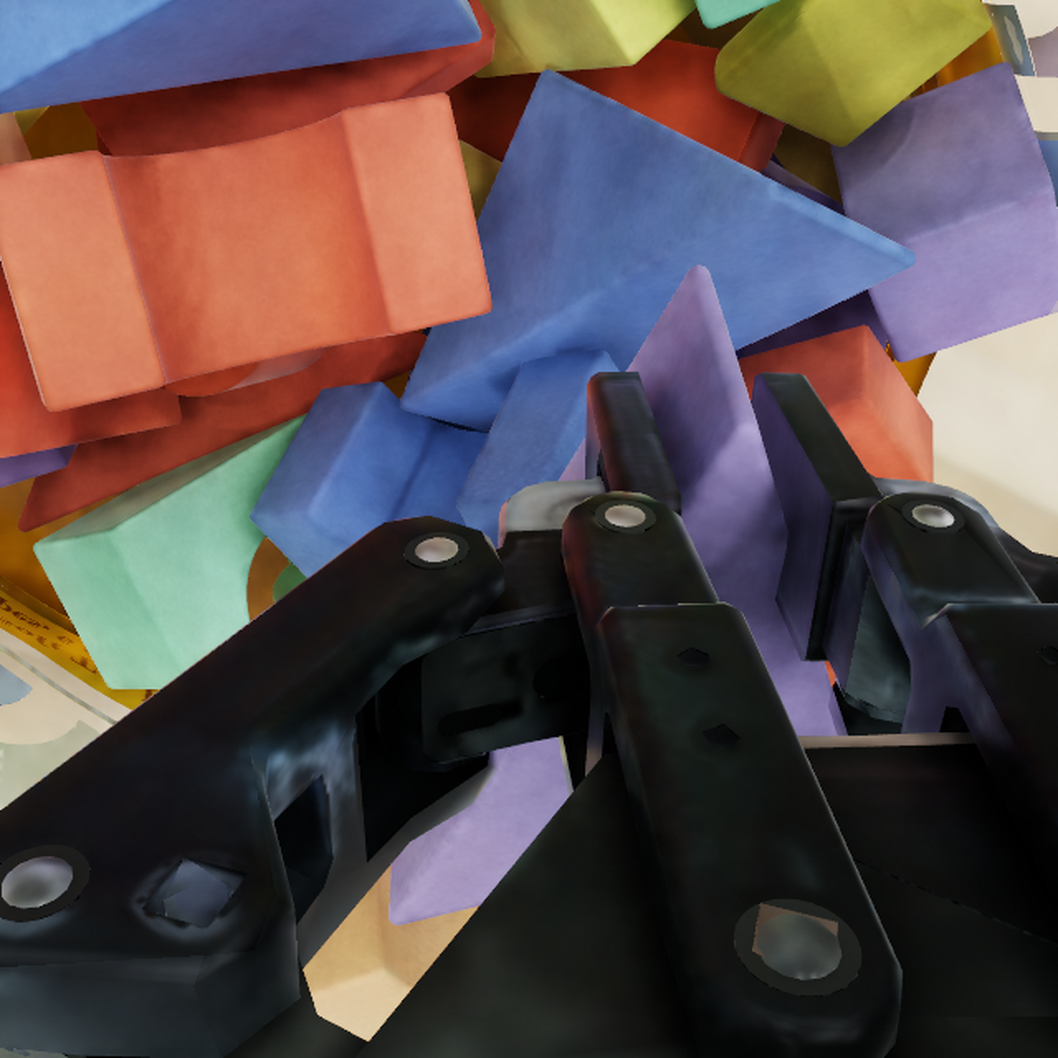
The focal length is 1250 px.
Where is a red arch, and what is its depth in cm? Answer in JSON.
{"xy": [319, 247], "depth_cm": 21.6}
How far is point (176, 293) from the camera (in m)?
0.210
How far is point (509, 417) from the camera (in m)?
0.235
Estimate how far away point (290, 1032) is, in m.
0.078
